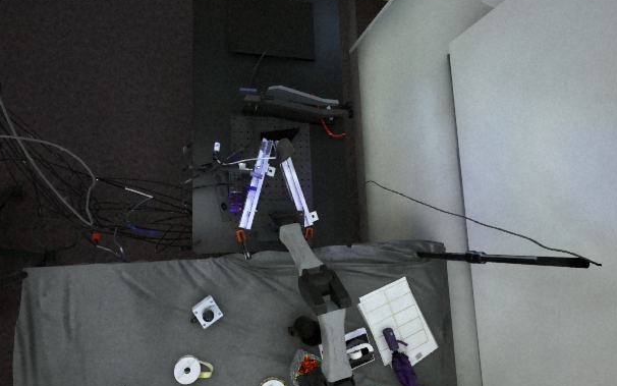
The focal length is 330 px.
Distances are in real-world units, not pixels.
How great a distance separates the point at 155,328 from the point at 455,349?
1.151 m

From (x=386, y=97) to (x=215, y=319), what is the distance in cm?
143.6

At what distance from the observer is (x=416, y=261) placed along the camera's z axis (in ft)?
4.548

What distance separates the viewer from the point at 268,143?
120.8cm

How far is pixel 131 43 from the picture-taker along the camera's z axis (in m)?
1.828

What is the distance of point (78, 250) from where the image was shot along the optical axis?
160.0 centimetres

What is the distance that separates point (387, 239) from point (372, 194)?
11.69 inches

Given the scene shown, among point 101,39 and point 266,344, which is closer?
point 266,344

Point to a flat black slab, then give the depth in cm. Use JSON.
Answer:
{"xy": [277, 28], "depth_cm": 130.9}

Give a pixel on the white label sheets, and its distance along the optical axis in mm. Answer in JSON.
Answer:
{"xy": [386, 302], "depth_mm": 1318}

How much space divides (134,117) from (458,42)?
1.618 metres

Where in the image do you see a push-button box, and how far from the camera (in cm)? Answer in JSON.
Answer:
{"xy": [201, 311], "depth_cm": 104.6}

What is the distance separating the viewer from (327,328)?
78.9 centimetres

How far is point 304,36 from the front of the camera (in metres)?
1.343

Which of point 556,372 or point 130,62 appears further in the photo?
point 130,62

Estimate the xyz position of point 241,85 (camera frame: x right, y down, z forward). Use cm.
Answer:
(-25.8, -41.2, 125.3)

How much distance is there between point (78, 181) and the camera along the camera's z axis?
163.9cm

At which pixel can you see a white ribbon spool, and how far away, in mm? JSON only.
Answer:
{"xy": [194, 373], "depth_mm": 1046}

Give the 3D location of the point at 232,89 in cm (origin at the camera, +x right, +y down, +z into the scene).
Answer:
(-29.0, -39.3, 123.9)

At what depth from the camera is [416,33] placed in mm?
1634

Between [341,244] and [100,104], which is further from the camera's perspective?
[100,104]
